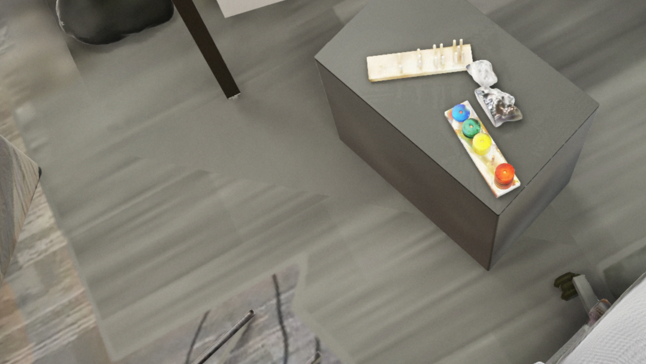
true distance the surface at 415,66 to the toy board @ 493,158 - 27 cm.
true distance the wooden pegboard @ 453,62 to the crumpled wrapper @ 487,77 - 8 cm.
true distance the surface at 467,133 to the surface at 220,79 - 77 cm.
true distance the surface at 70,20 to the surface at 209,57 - 58 cm.
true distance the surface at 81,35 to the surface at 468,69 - 121 cm.
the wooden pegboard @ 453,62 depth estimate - 172 cm.
